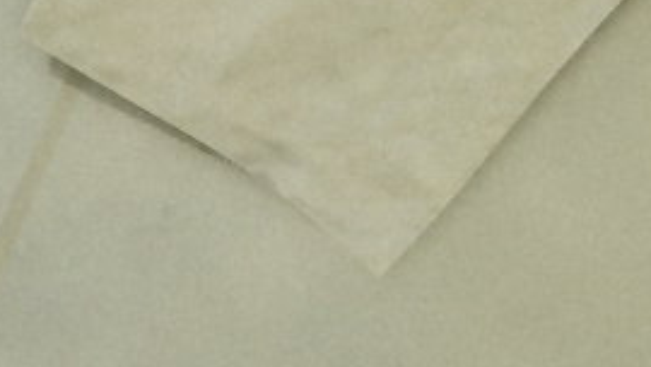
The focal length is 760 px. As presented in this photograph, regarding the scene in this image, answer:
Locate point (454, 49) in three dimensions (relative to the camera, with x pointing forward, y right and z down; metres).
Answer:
(0.256, 0.044, -0.046)

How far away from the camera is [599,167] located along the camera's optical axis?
0.267 metres

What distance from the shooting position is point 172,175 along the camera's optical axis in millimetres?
281

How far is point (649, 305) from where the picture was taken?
0.896ft

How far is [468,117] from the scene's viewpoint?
0.861 feet

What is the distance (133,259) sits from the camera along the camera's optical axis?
287 mm

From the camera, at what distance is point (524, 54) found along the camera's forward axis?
255 mm

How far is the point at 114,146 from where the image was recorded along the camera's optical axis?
0.281 meters

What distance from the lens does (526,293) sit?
0.276 m

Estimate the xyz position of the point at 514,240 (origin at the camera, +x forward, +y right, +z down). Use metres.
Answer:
(0.274, 0.069, 0.021)

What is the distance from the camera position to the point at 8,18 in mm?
275

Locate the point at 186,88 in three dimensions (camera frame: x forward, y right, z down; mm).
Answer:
(259, -46, -32)

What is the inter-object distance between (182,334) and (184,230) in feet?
0.130
